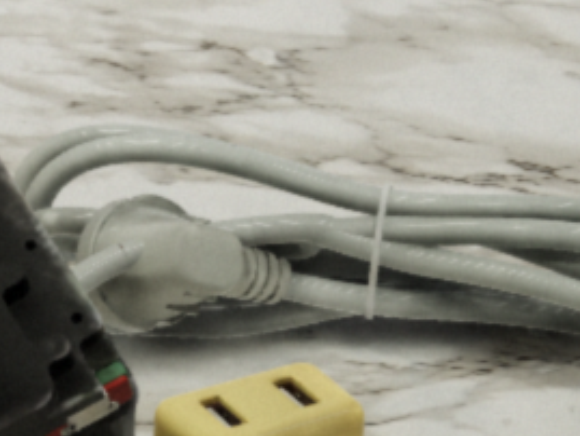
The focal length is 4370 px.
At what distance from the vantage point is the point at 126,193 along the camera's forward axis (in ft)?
3.893

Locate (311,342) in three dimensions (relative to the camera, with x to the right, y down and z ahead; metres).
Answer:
(0.006, 0.032, 1.117)

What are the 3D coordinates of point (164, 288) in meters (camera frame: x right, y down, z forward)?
(-0.031, 0.017, 1.090)

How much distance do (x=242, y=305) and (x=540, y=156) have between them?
0.125m

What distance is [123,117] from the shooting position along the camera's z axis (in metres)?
1.227

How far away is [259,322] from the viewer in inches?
43.85

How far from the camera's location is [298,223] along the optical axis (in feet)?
3.614

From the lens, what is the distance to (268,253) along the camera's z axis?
1105 mm

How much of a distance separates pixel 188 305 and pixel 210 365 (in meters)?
0.017

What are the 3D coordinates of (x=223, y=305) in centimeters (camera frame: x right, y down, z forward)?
(-1.7, 2.3, 112.7)

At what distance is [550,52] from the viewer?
1273 mm

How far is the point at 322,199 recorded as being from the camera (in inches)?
43.61

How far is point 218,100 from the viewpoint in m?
1.238

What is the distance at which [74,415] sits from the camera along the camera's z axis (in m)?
0.845
